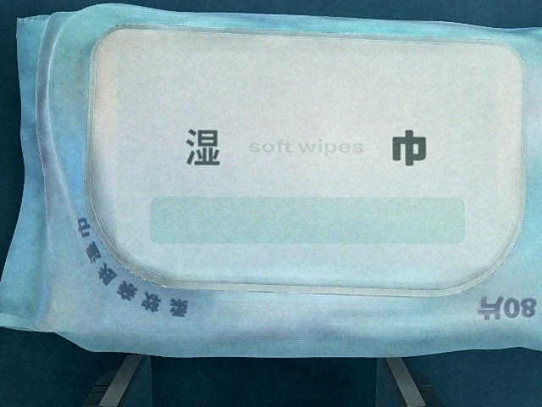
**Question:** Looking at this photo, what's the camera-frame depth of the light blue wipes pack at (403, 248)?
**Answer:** Approx. 16.3 cm

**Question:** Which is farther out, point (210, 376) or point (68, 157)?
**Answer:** Point (210, 376)

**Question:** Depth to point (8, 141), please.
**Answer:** Approx. 24.1 cm

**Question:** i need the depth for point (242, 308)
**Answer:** Approx. 16.9 cm

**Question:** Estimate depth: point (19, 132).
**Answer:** Approx. 24.1 cm

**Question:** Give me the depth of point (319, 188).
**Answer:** Approx. 16.3 cm

